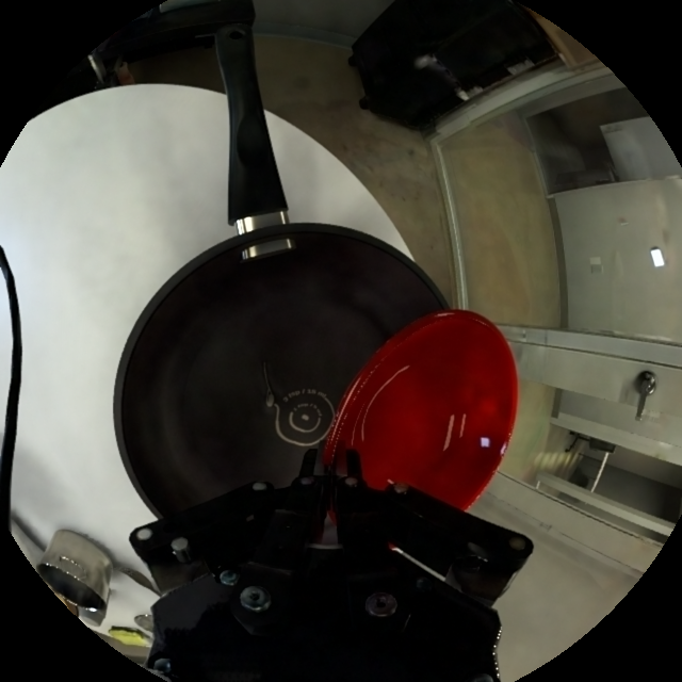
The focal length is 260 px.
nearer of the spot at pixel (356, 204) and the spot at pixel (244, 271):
the spot at pixel (244, 271)
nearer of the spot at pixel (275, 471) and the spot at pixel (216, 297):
the spot at pixel (216, 297)
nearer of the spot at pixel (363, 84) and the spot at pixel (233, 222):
the spot at pixel (233, 222)
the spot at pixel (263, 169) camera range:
142 mm
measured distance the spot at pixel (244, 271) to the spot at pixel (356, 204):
133 mm
